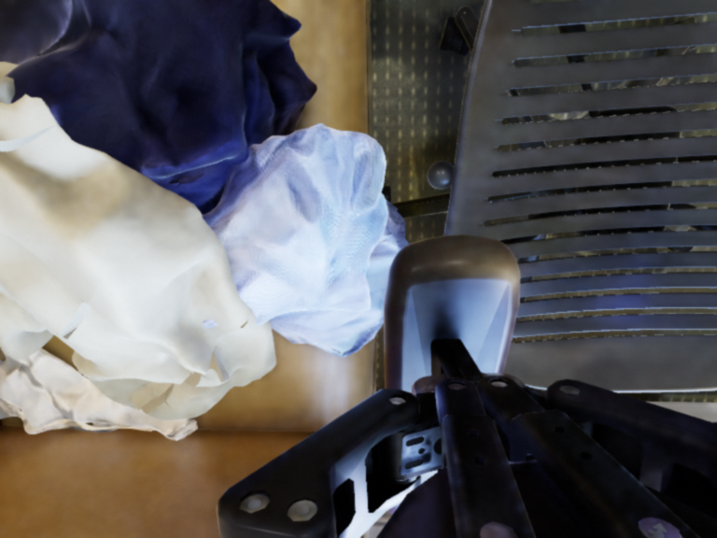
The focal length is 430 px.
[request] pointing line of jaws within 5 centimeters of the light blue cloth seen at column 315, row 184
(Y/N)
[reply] N
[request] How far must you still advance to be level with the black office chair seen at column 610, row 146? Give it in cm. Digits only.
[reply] 30.5
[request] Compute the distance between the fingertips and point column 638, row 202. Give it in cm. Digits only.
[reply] 42.4
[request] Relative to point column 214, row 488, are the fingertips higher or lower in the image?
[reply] higher
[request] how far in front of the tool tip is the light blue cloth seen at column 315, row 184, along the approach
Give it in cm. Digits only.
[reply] 24.2
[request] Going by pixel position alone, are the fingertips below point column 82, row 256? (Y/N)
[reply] Y
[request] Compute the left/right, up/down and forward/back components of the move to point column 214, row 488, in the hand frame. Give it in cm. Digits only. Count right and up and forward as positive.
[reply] -20.5, -28.7, 27.9
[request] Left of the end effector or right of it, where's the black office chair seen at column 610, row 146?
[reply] right
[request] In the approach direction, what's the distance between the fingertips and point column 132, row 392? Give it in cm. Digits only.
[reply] 28.3
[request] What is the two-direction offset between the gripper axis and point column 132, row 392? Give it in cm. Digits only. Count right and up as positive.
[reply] -29.0, -16.5
